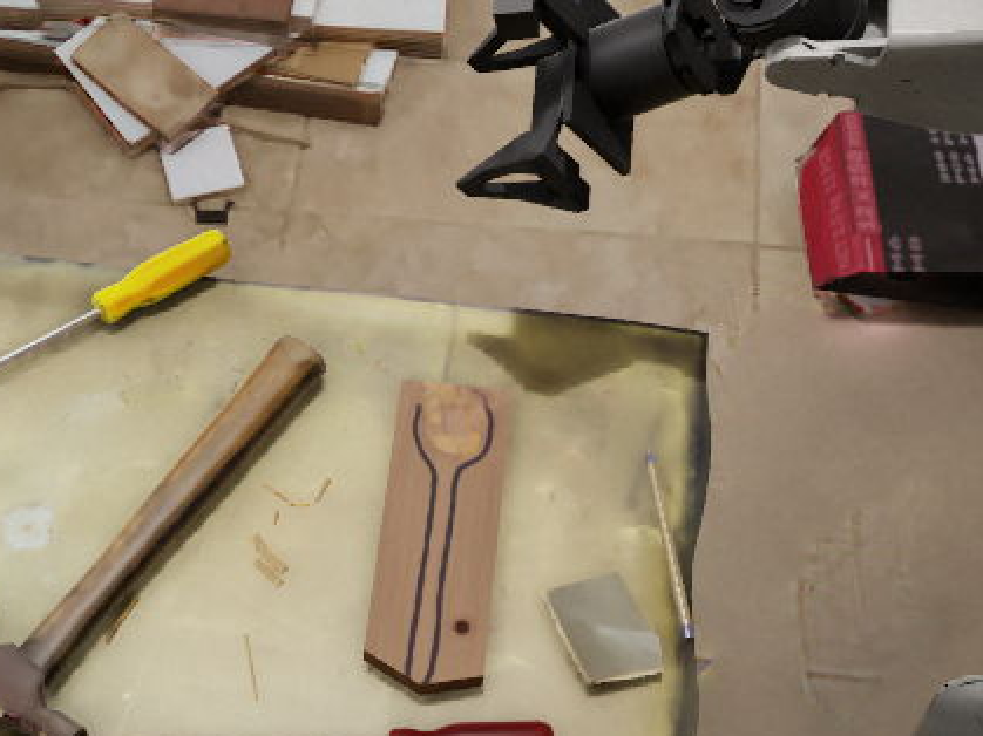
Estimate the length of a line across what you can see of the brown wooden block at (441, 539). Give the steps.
True size: about 7.2 cm
Edges: (380, 533), (496, 545)
Apparent size = sqrt((496 - 380)^2 + (545 - 533)^2) = 117 px
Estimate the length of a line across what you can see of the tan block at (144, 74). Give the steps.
True size: about 9.5 cm
Edges: (119, 105), (166, 49)
Apparent size = sqrt((166 - 119)^2 + (105 - 49)^2) = 73 px
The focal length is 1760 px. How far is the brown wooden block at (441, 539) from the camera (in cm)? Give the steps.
Depth = focal length * true size / apparent size = 1760 * 7.2 / 117 = 108.3 cm
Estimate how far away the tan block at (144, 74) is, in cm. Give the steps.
Depth = focal length * true size / apparent size = 1760 * 9.5 / 73 = 229.0 cm
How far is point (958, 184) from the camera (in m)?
1.99
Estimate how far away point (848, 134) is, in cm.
203.4
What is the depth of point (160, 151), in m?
2.23
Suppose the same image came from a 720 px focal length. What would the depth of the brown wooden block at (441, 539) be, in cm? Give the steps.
Depth = focal length * true size / apparent size = 720 * 7.2 / 117 = 44.3 cm
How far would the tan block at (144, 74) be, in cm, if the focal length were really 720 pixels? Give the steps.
Depth = focal length * true size / apparent size = 720 * 9.5 / 73 = 93.7 cm
